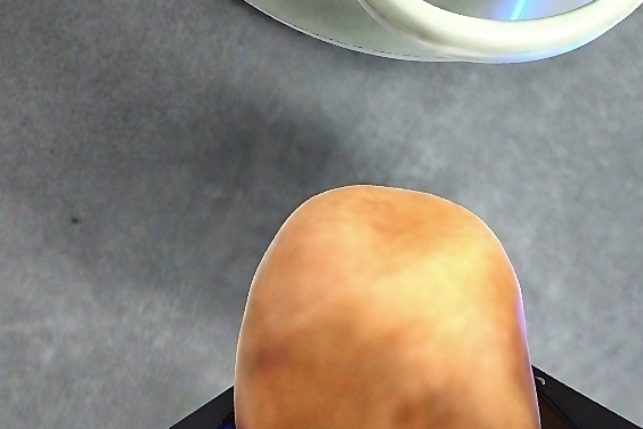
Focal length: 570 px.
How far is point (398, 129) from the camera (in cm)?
22.6
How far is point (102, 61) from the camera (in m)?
0.224
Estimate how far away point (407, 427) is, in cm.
8.4
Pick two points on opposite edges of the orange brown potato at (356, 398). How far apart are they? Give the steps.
Real size ≈ 5.1 cm
Opposite edges: (233, 398), (536, 398)
Size in the image = 536 - 233 = 303 px
